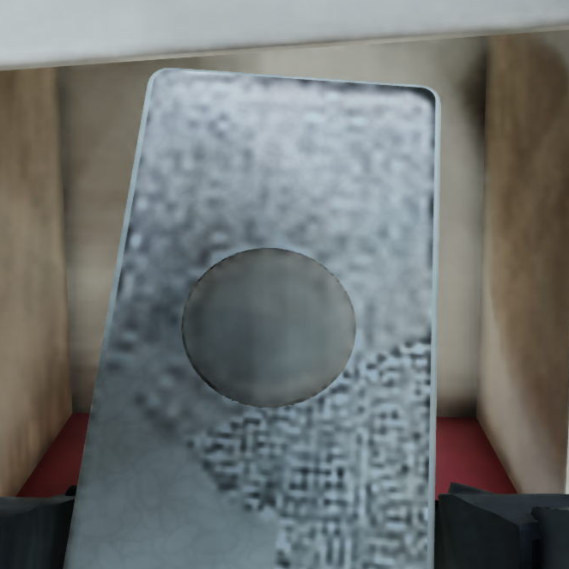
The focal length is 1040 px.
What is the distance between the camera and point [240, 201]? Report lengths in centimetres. 12.1
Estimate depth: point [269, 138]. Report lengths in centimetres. 12.5
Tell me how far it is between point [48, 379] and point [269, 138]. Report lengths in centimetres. 11.9
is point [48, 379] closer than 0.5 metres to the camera Yes
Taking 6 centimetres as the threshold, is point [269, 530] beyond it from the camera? Yes
